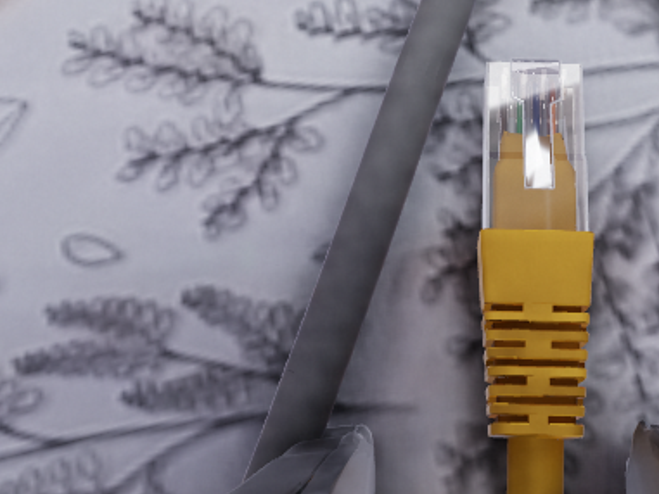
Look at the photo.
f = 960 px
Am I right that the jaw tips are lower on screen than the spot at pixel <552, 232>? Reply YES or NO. YES
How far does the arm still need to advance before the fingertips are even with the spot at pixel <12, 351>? About 1 cm
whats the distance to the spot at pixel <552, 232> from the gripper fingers About 2 cm
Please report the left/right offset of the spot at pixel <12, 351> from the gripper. Left by 6 cm
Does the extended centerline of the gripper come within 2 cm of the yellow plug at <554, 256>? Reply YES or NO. YES
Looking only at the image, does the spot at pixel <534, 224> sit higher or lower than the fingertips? Higher
